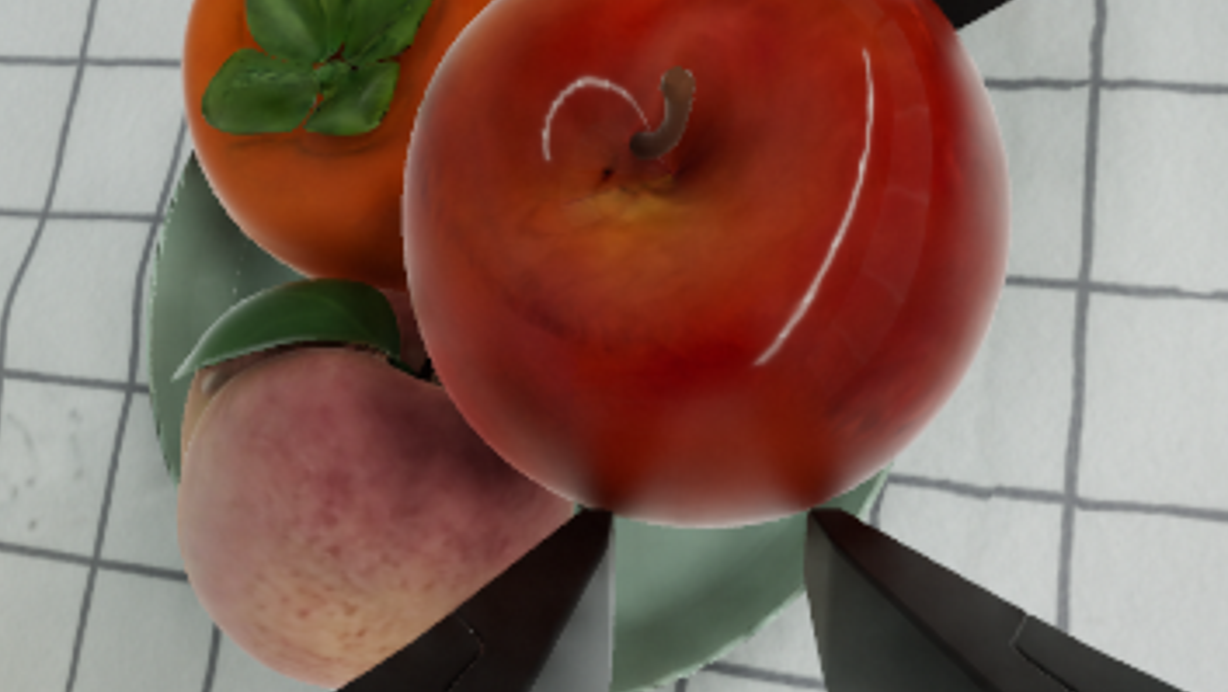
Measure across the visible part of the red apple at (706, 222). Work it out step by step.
Actual size ≈ 6.8 cm
Edge pixels: (403, 222), (1012, 222)
Size in the image = 1012 - 403 = 609 px
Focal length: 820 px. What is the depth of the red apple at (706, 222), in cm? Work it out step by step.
Depth = focal length × actual size / size in the image = 820 × 6.8 / 609 = 9.2 cm
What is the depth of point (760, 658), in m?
0.18
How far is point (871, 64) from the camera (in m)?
0.08
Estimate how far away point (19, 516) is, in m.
0.23
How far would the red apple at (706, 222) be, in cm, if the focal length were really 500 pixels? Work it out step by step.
Depth = focal length × actual size / size in the image = 500 × 6.8 / 609 = 5.6 cm
